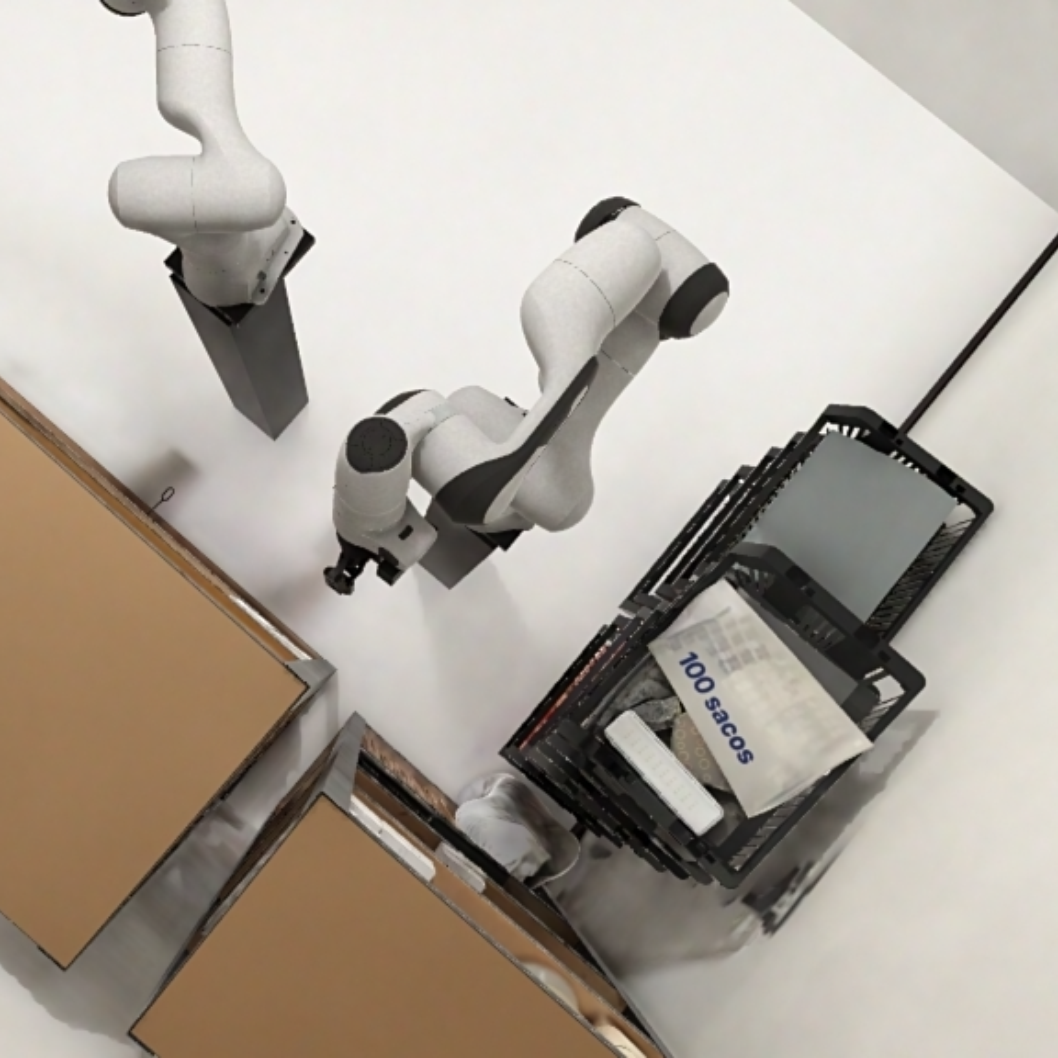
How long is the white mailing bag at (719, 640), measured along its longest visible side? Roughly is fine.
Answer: 0.3m.
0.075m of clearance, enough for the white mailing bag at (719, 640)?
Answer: Nope.
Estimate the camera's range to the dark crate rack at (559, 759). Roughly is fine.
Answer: 2.1m.
